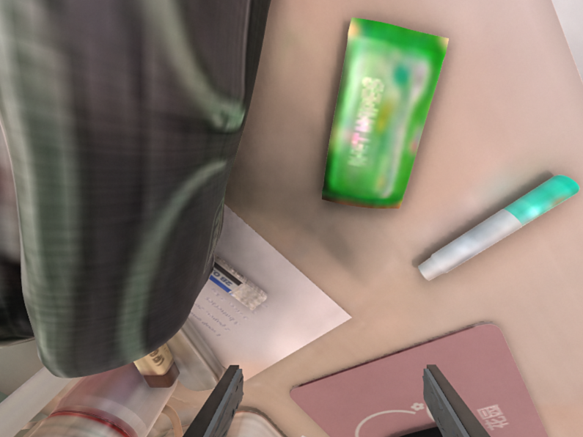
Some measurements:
which of the surface at (69, 276) and the green packet at (389, 108) does the camera see from farther away
The green packet at (389, 108).
Along the viewing direction, how far away is the surface at (335, 387)? [m]
0.229 m.
For the log: distance between the green packet at (389, 108) and the surface at (520, 221)? [m]
0.108 m.
